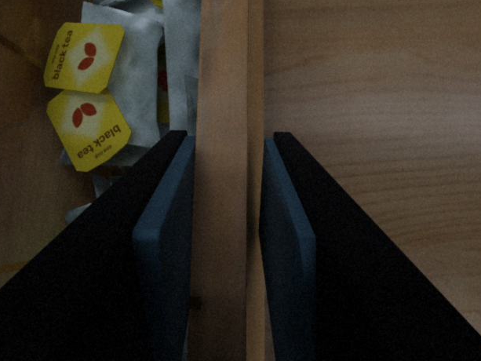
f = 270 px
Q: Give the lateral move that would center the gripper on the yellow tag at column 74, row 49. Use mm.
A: 55 millimetres to the left
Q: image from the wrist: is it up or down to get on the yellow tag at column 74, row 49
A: up
